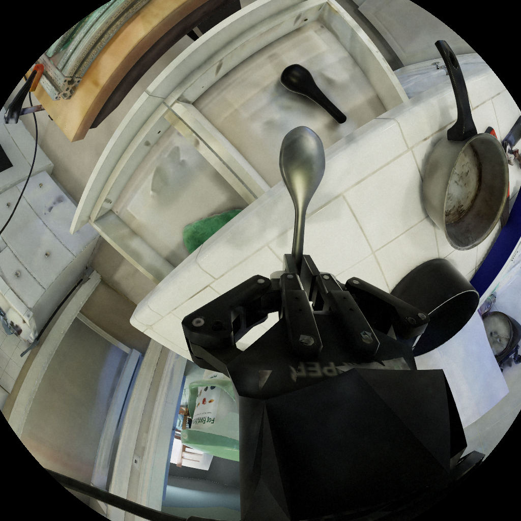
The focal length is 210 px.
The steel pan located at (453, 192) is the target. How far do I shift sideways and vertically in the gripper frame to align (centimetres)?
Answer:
The alignment correction needed for the steel pan located at (453, 192) in the gripper's frame is 25.1 cm to the right and 8.4 cm up.
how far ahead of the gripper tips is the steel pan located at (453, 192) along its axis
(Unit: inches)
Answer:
2.6 in.
